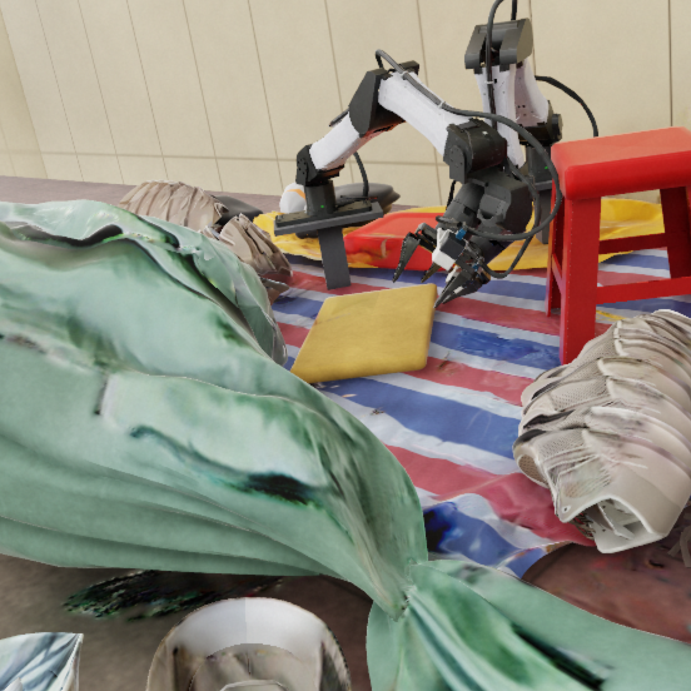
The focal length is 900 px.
Operator: Estimate the real-world distance between the surface at (447, 308) and the red plastic stool at (606, 159). In cm, please. Round it. Use a full sentence.
Robot: The distance of the surface at (447, 308) from the red plastic stool at (606, 159) is about 47 centimetres.
Operator: Estimate depth: the surface at (289, 488). In cm, please. Round it. Use a full sentence.
Robot: Looking through the camera, the surface at (289, 488) is about 84 centimetres away.
Operator: How far off is the red plastic stool at (606, 159) from whoever took this picture, in cm? Round it. Use a full sentence.
Robot: Along the camera's viewing axis, the red plastic stool at (606, 159) is 129 centimetres out.
Operator: How far away from the viewer does the surface at (155, 233) sit, in cm? Round it. Use a full sentence.
Robot: The surface at (155, 233) lies at roughly 118 centimetres from the camera.
Operator: Depth reading at the surface at (493, 512), in cm? Round it. Use a full sentence.
Robot: From where the picture was taken, the surface at (493, 512) is about 103 centimetres away.
Operator: Pick the nearer of the surface at (447, 308) and the surface at (630, 431). Use a full sentence.
Robot: The nearer to the camera, of the surface at (447, 308) and the surface at (630, 431), is the surface at (630, 431).
Operator: When you look at this photo, can you tell me which of the two, the surface at (75, 324) or the surface at (493, 343), is positioned farther away from the camera that took it? Use a full sentence.
Robot: In this photo, of the surface at (75, 324) and the surface at (493, 343), the more distant one is the surface at (493, 343).
